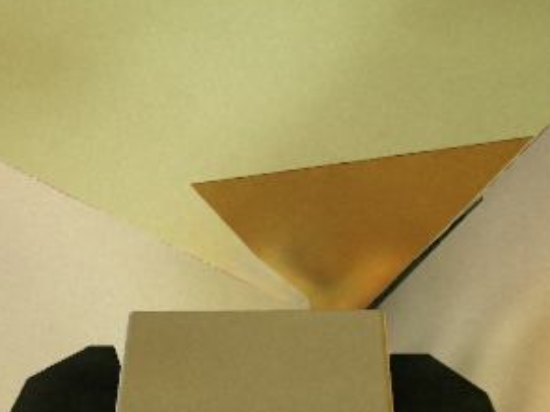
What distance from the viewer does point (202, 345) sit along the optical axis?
0.499ft

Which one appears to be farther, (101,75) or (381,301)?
(381,301)

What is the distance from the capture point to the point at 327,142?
24.1 cm

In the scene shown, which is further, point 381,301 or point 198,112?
point 381,301

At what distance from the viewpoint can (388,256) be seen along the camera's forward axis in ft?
0.843

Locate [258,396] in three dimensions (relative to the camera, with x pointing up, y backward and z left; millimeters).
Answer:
(-20, -146, 2)

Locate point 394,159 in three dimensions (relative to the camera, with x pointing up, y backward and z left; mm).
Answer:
(8, -243, -21)

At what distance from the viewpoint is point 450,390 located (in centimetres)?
15.0

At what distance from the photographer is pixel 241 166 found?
24.4 cm

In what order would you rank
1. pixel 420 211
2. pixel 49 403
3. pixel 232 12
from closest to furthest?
1. pixel 49 403
2. pixel 232 12
3. pixel 420 211

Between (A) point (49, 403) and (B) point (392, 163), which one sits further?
(B) point (392, 163)

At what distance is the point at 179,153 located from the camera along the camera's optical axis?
24.3cm

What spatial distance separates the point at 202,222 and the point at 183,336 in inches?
3.94

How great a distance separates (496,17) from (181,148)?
59 mm

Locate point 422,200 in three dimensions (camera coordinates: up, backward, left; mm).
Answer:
(1, -248, -26)

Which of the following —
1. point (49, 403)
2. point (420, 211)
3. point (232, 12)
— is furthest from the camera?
point (420, 211)

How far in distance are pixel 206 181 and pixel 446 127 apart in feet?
0.142

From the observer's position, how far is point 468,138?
240 millimetres

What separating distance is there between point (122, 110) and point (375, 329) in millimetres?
96

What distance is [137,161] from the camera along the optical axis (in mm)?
244

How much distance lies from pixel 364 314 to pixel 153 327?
0.023 m

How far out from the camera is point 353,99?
0.771 feet

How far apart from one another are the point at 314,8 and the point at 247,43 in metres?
0.013
